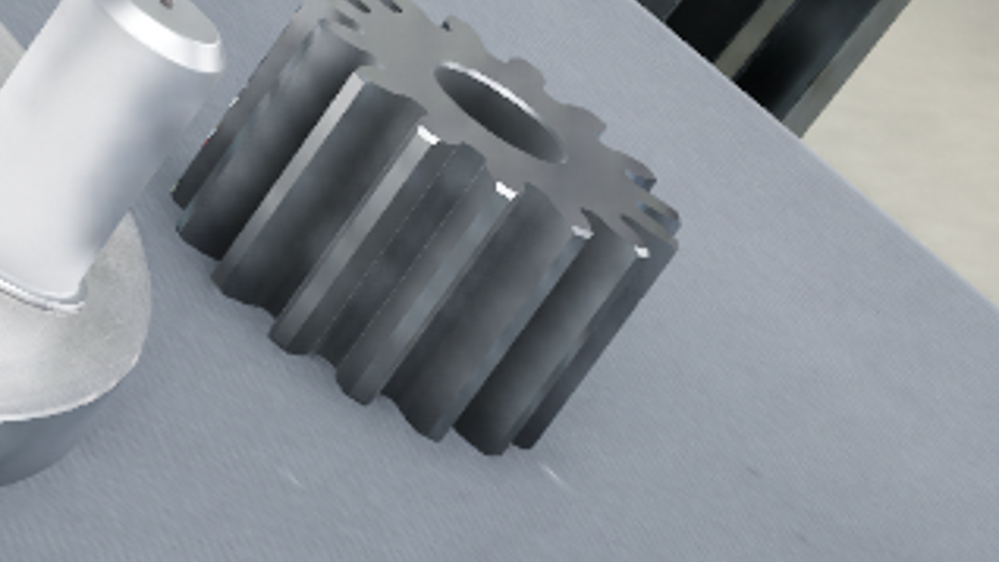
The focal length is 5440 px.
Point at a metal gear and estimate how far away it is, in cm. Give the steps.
Location: (457, 265)
Opposite edges: (241, 91), (605, 346)
Apparent size = √((605 − 241)² + (346 − 91)²) = 444 px
Physical size ≈ 4.2 cm
Depth = focal length × physical size / apparent size = 5440 × 4.2 / 444 = 51.5 cm
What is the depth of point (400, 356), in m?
0.50
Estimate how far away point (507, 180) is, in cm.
49.6
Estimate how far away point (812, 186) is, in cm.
66.1
